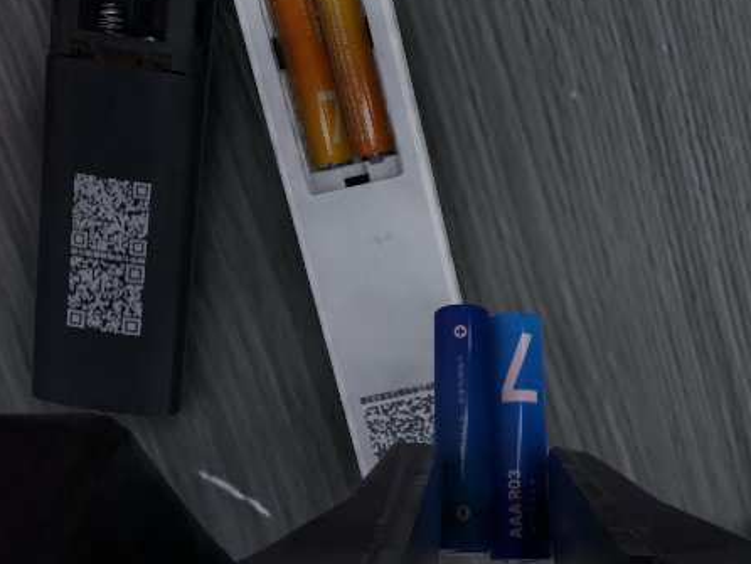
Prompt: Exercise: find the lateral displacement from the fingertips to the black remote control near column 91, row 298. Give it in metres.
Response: 0.101 m to the left

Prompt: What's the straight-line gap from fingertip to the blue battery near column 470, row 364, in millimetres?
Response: 15 mm

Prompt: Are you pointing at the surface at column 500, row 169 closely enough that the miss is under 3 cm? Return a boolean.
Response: true

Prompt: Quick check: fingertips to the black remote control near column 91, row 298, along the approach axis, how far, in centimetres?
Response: 7.1 cm

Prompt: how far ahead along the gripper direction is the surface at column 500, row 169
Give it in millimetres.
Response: 99 mm

